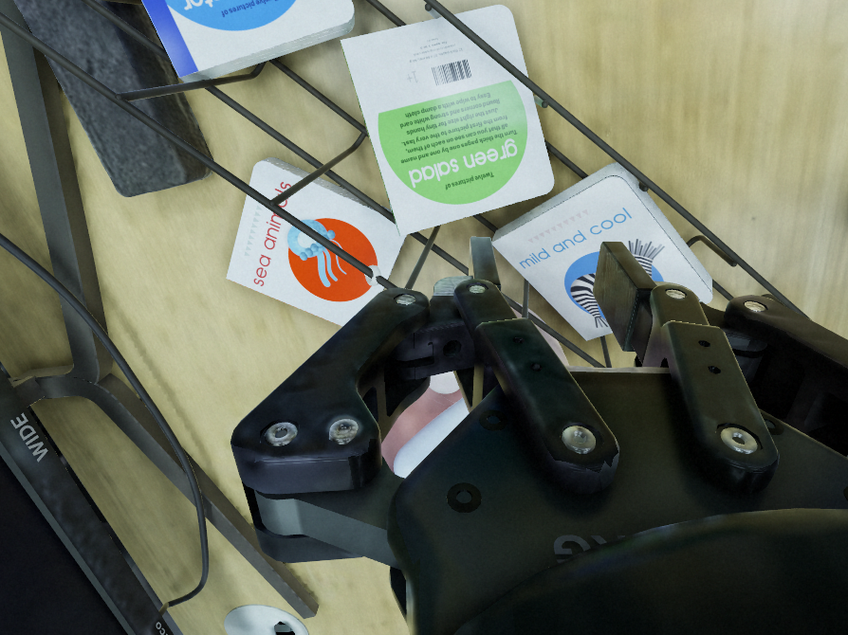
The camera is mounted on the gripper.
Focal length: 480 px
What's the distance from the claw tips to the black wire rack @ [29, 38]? 21 centimetres
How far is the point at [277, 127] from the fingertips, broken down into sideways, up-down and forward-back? Left 14 centimetres / up 2 centimetres / forward 15 centimetres
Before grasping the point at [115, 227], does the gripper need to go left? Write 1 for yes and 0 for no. 1
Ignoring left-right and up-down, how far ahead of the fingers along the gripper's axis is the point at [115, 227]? 16 centimetres
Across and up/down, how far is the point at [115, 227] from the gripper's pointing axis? Left 27 centimetres / down 5 centimetres
